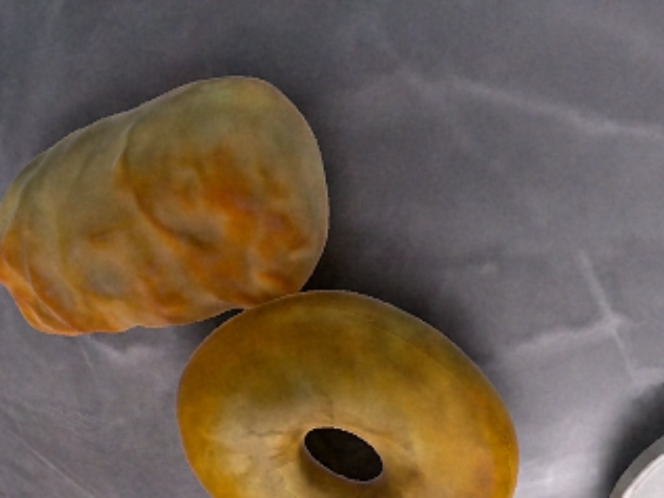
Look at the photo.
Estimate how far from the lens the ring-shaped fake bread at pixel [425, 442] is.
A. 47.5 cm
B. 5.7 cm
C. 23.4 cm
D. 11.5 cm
D

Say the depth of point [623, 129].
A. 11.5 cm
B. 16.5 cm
A

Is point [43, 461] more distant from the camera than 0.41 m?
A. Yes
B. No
B

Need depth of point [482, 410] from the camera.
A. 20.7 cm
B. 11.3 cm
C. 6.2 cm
B

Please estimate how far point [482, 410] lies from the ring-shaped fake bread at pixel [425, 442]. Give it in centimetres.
1.6 cm

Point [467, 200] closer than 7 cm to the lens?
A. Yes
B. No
B

